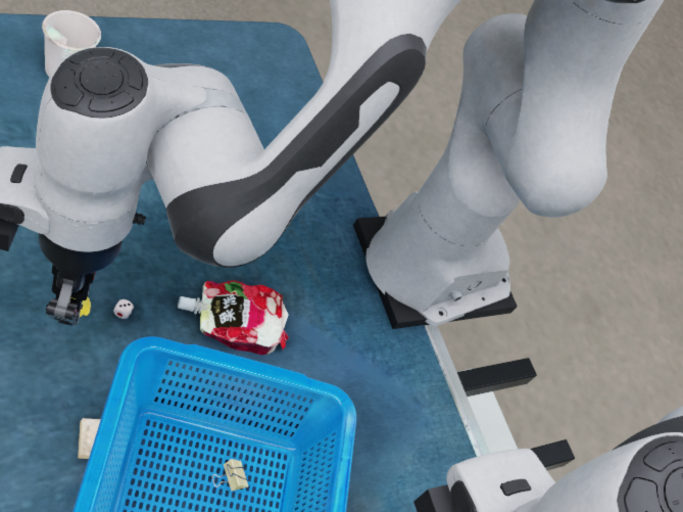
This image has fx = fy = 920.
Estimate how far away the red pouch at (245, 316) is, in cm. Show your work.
True size ~ 11.7 cm
Edges: (194, 308), (284, 323)
Size in pixels = sqrt((284 - 194)**2 + (323 - 308)**2) = 91 px
Depth = focal length * true size / size in pixels = 920 * 11.7 / 91 = 118.3 cm
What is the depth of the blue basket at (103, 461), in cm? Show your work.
True size ~ 26.8 cm
Edges: (87, 460), (347, 491)
Size in pixels = sqrt((347 - 87)**2 + (491 - 460)**2) = 262 px
Depth = focal length * true size / size in pixels = 920 * 26.8 / 262 = 94.1 cm
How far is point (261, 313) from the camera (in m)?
1.154
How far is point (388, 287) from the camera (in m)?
1.255
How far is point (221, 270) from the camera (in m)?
1.193
